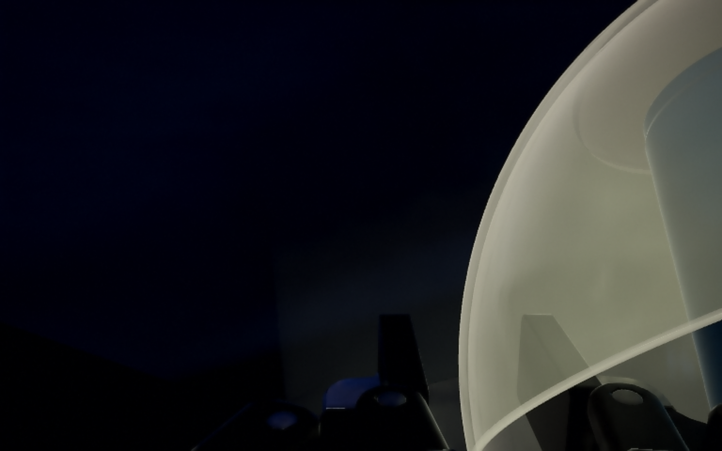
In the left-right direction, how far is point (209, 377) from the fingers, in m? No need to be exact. Left: 0.09 metres.
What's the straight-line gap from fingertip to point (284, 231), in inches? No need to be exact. Around 4 inches.
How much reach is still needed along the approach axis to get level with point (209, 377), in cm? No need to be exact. Around 17 centimetres.
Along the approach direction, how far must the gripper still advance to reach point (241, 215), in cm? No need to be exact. Around 7 centimetres.
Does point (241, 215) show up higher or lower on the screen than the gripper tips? Higher.
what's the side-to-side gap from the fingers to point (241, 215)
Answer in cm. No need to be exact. Left: 6 centimetres.
